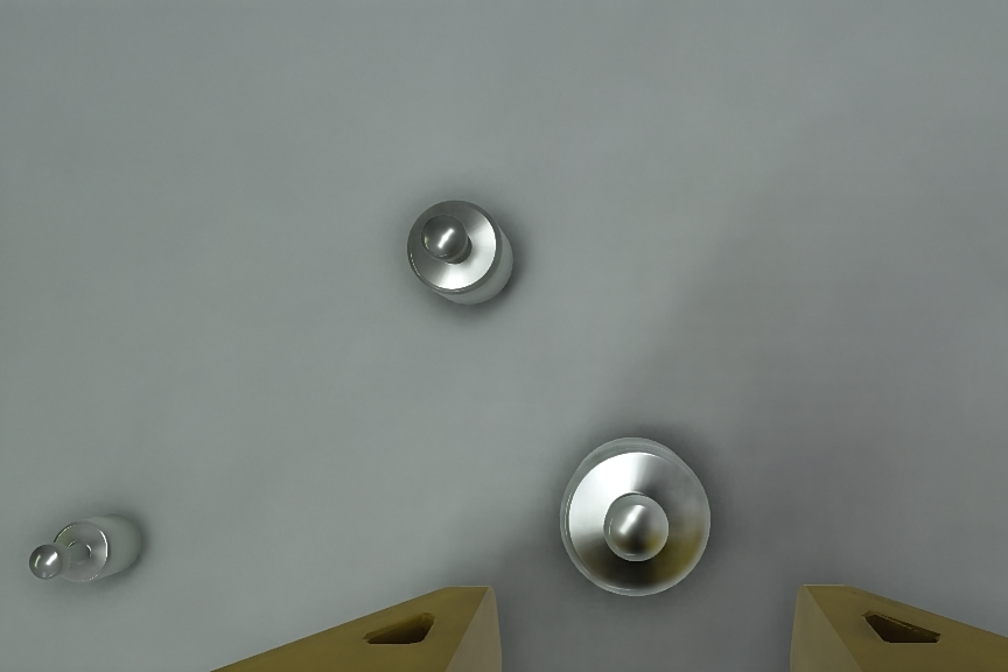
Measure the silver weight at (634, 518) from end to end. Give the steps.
Actual span: about 2.0 cm
Edges: (580, 464), (688, 572)
Span in the image = sqrt((688 - 580)^2 + (572 - 464)^2) = 153 px
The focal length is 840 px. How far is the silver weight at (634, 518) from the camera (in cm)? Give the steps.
Depth = focal length * actual span / span in the image = 840 * 2.0 / 153 = 11.0 cm
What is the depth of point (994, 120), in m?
0.13
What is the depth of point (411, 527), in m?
0.13
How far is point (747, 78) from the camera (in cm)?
13.2
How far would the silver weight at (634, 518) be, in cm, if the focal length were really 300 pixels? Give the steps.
Depth = focal length * actual span / span in the image = 300 * 2.0 / 153 = 3.9 cm
